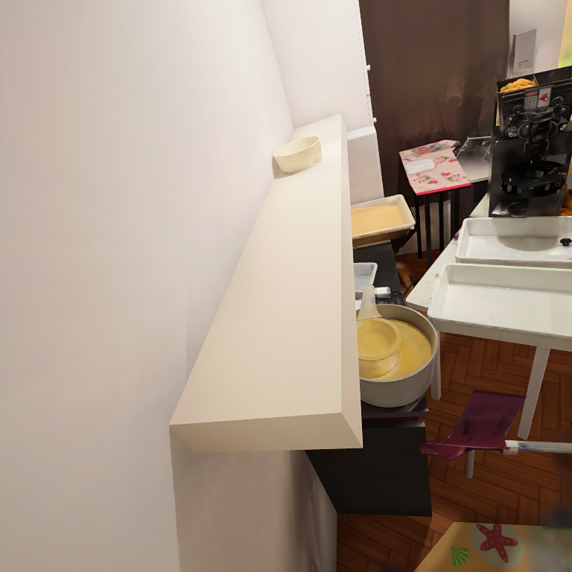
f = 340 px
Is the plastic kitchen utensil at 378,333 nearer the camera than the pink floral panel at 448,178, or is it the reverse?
The plastic kitchen utensil
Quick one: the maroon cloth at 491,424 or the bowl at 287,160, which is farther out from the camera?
The bowl
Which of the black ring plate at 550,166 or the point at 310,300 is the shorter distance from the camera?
The point at 310,300
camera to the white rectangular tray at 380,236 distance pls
About 1.66 metres
